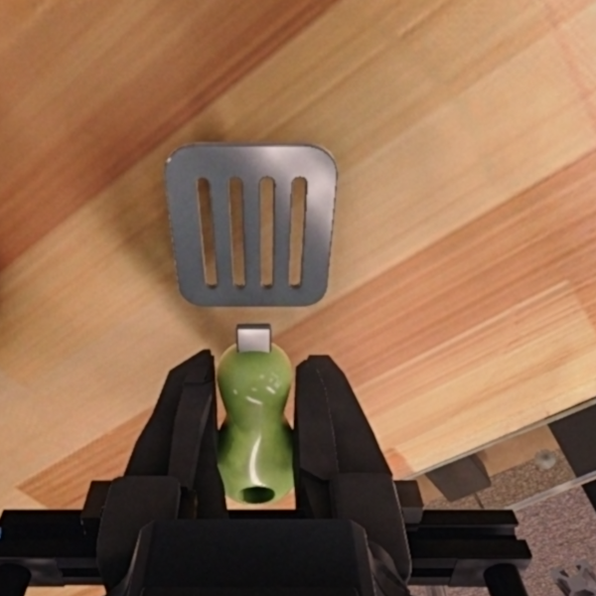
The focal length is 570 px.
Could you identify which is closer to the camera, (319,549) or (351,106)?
(319,549)

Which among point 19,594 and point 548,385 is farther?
point 548,385

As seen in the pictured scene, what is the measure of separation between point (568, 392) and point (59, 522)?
146 mm

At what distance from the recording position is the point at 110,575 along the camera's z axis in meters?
0.093

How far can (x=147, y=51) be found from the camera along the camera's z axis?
0.379ft

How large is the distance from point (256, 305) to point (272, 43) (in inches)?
2.19

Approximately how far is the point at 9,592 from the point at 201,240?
73mm

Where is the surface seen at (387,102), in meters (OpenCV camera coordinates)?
(0.019, -0.042, 0.125)

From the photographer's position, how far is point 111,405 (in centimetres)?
17.0

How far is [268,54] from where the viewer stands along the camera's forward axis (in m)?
0.117

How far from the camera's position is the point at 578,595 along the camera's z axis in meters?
0.294

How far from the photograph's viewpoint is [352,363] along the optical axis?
0.165 m

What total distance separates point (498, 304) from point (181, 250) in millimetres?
88

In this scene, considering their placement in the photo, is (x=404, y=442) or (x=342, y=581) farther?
(x=404, y=442)

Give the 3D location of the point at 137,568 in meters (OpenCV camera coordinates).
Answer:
(-0.019, 0.033, 0.066)

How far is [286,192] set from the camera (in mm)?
110

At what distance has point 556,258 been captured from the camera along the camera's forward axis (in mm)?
149
